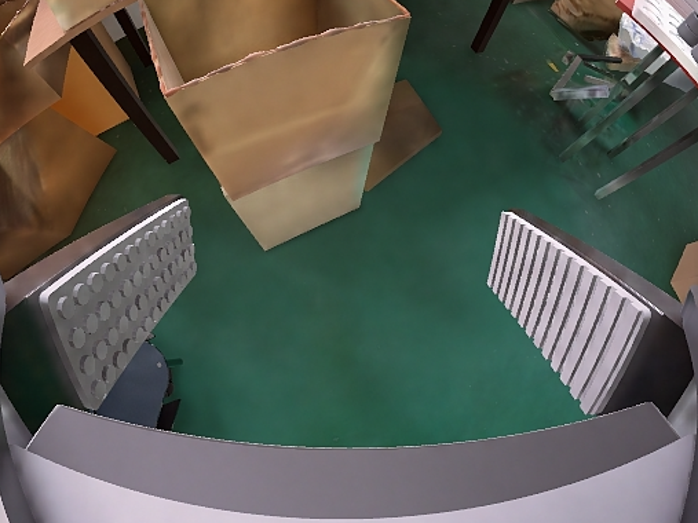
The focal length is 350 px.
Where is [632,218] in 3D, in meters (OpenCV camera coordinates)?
(1.238, -0.189, 1.143)

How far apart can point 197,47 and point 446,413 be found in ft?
3.712

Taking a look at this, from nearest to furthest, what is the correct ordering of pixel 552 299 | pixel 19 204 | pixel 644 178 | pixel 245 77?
pixel 552 299 < pixel 245 77 < pixel 19 204 < pixel 644 178

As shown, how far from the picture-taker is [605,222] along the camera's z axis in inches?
44.32

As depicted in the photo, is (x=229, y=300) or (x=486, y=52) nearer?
(x=229, y=300)

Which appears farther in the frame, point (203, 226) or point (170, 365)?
point (203, 226)

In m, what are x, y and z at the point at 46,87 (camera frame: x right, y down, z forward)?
(-0.707, -0.407, 0.511)

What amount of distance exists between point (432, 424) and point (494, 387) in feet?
0.755

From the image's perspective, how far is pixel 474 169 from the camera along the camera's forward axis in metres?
1.127

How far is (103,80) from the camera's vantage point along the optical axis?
0.614 m

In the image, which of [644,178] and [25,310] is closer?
[25,310]

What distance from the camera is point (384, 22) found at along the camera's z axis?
1.130ft

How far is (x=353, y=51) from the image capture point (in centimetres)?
37.7

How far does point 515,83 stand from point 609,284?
157.7 centimetres

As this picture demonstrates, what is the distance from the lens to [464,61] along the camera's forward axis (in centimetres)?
124.4

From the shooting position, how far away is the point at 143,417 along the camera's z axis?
662mm

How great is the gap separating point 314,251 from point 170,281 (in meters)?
0.964

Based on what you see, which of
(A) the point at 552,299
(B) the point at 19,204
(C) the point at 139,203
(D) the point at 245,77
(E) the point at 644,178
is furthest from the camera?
(E) the point at 644,178

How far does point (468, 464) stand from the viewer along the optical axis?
0.72 inches

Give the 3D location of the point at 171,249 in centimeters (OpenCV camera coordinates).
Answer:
(-4.1, -0.3, 7.2)

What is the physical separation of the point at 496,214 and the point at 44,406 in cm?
121.0

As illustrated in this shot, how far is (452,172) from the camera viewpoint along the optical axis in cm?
111.9

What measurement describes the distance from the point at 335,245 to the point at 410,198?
11.42 inches
